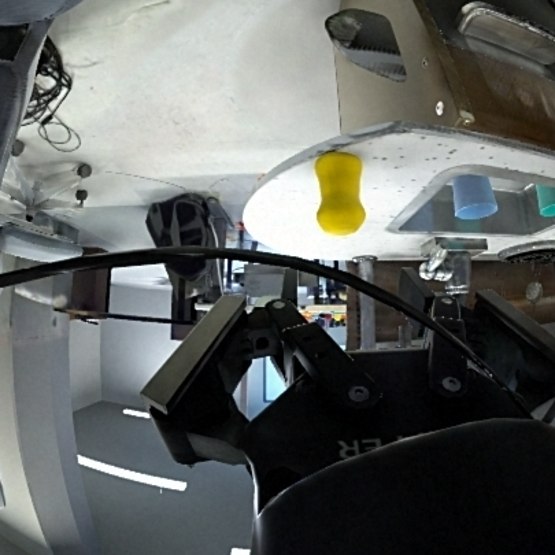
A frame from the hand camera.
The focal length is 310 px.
(1) Is the robot's tool lined up with the yellow toy at (x=336, y=203), allowing 2 centimetres of error?
a. Yes
b. No
Solution: b
(2) Give the end-effector-frame move to the surface at (x=348, y=311), all three parts.
a. right 5.8 centimetres, then up 20.9 centimetres, then forward 29.6 centimetres
b. left 5.8 centimetres, then down 20.9 centimetres, then forward 29.6 centimetres
c. right 5.8 centimetres, then down 20.9 centimetres, then forward 29.6 centimetres
d. left 5.8 centimetres, then up 20.9 centimetres, then forward 29.6 centimetres
Solution: c
(3) What's the approach distance from the fingertips to the yellow toy at (x=336, y=203)?
a. 5.1 centimetres
b. 2.6 centimetres
Solution: b
(4) How far would the fingers have to move in a straight line to touch the surface at (x=420, y=219)?
a. 11.0 centimetres
b. 108.2 centimetres
c. 50.6 centimetres
d. 23.6 centimetres
Solution: d
(5) How far sideways must you move the gripper to be aligned with the surface at (x=443, y=214)?
a. right 15.8 centimetres
b. left 15.8 centimetres
Solution: a
(6) How far forward is the surface at (x=443, y=214), measured from the fingertips along where the gripper points?
a. 9.8 centimetres
b. 20.5 centimetres
Solution: b
